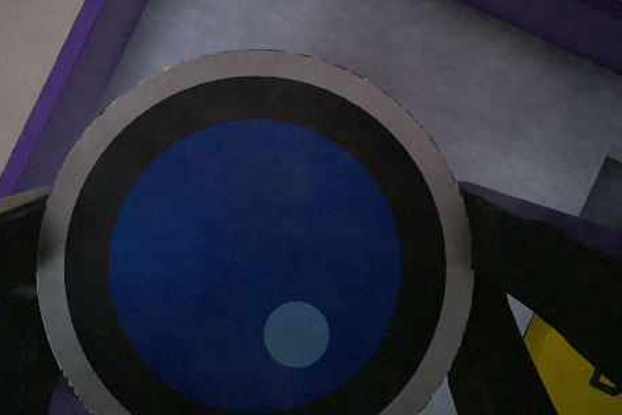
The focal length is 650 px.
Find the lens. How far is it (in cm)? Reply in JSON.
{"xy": [167, 289], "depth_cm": 7.9}
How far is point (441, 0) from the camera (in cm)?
15.2
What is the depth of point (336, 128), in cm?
8.0
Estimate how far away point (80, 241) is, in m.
0.079
